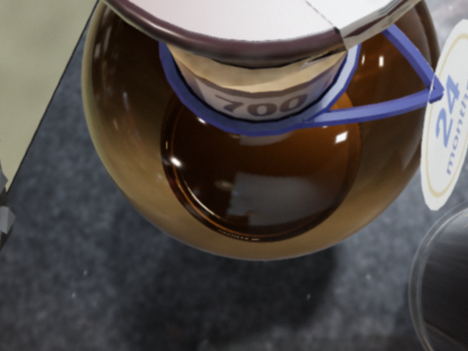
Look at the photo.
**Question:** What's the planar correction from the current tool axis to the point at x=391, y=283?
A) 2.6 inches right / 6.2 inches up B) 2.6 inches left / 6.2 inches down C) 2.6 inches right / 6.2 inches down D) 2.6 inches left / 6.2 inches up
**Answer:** C) 2.6 inches right / 6.2 inches down

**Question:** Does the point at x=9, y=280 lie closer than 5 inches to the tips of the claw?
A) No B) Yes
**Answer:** A) No

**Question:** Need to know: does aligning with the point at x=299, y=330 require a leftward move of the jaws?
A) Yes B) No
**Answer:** B) No

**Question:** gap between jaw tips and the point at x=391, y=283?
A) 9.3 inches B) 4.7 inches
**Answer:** A) 9.3 inches

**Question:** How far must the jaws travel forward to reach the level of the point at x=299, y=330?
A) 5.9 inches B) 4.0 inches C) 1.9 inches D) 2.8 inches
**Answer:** A) 5.9 inches

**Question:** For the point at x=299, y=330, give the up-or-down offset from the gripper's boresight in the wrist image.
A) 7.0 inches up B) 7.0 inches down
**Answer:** B) 7.0 inches down

